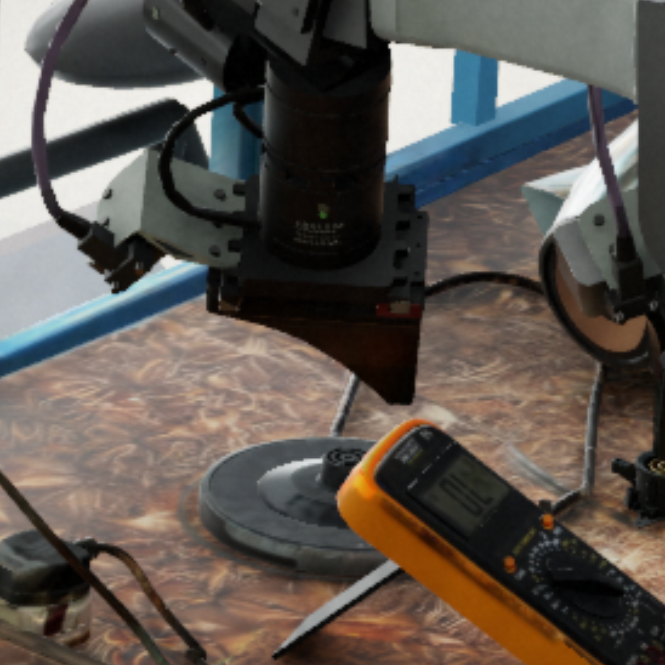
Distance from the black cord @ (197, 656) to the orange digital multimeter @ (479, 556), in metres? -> Approximately 0.16 meters.
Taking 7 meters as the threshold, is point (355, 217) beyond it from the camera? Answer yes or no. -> No.
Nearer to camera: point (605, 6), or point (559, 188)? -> Point (605, 6).
